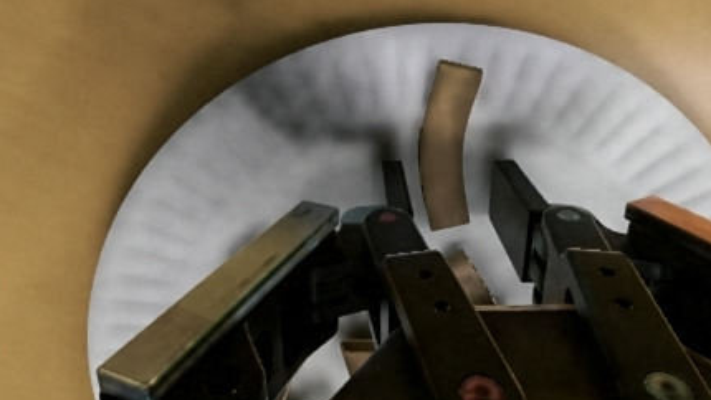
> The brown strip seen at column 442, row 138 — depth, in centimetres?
About 15.6 centimetres
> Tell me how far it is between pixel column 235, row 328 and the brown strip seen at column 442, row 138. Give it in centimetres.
About 9.0 centimetres
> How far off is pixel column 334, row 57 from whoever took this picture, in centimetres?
About 14.3 centimetres
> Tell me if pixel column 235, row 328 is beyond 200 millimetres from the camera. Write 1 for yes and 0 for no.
0
